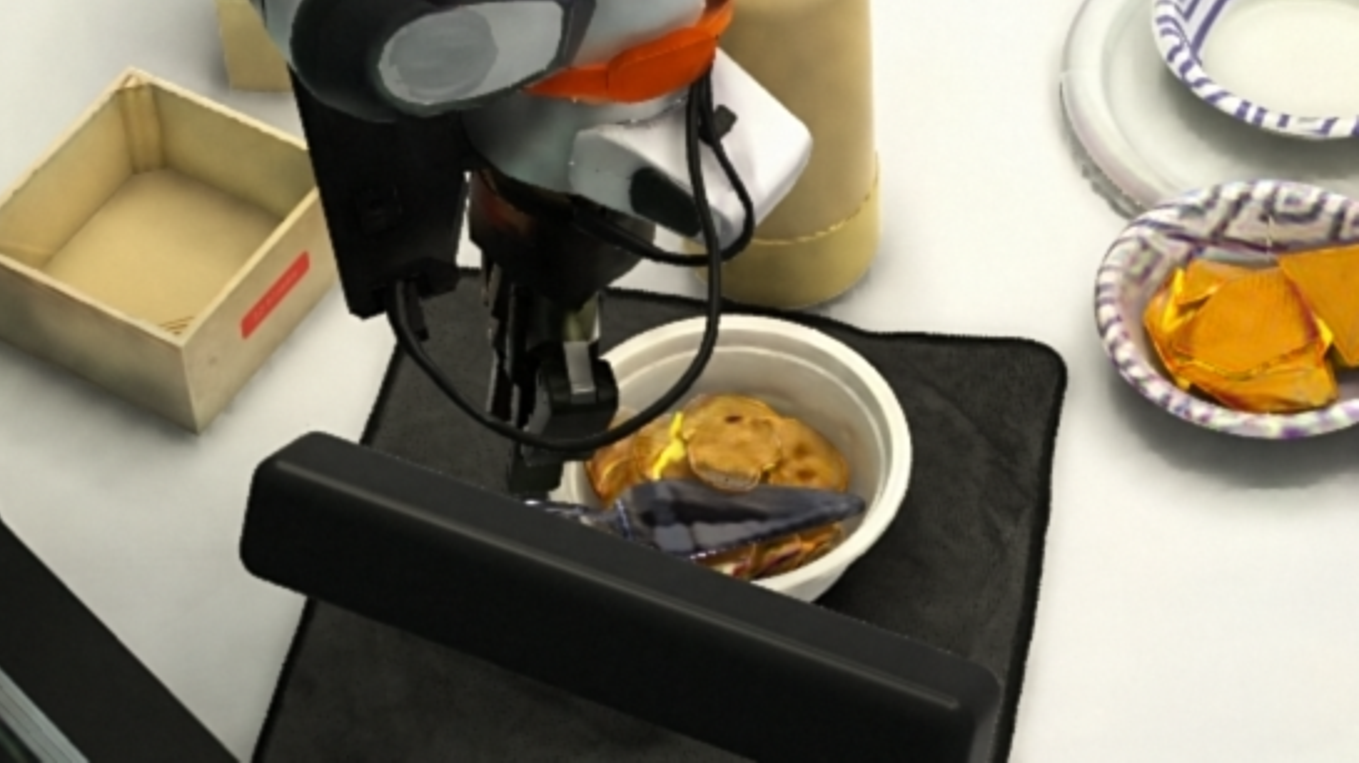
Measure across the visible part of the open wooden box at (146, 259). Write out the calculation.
True size ≈ 14.9 cm
Edge pixels: (52, 366), (268, 124)
Size in pixels = √((268 - 52)² + (366 - 124)²) = 324 px
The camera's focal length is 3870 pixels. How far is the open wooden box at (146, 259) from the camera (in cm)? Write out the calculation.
Depth = focal length × true size / size in pixels = 3870 × 14.9 / 324 = 178.0 cm
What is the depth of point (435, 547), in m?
0.85
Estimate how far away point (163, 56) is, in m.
1.94
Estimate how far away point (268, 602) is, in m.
1.68
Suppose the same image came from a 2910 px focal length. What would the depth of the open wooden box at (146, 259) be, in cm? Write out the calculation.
Depth = focal length × true size / size in pixels = 2910 × 14.9 / 324 = 133.8 cm
